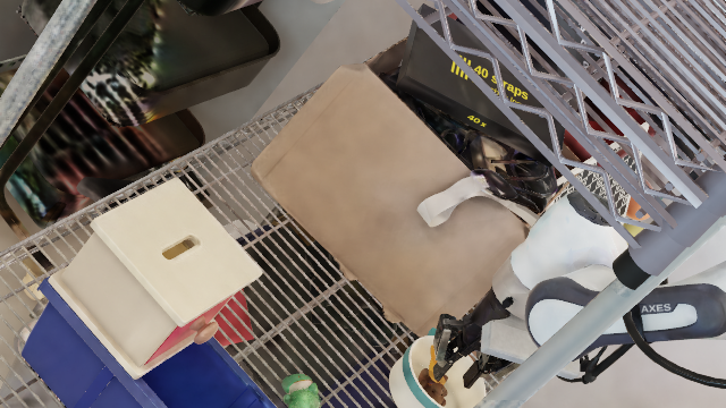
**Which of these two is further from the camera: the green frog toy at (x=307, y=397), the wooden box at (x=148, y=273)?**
the green frog toy

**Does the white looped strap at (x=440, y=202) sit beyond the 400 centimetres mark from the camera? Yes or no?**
no

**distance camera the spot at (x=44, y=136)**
around 291 centimetres

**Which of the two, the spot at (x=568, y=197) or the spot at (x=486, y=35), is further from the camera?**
the spot at (x=568, y=197)

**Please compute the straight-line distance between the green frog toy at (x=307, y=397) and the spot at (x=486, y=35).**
around 94 centimetres

